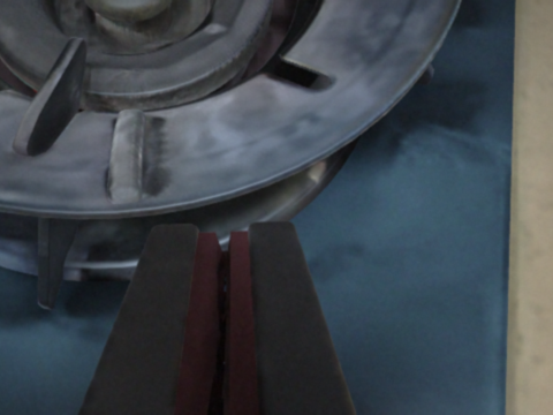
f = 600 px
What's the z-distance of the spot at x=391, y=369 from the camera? 226 millimeters
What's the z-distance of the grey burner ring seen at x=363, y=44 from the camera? 200 millimeters
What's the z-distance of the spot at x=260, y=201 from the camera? 243 millimeters
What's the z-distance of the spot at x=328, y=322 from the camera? 231 millimeters
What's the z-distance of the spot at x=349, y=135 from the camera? 174 millimeters
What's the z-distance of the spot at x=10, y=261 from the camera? 225 millimeters
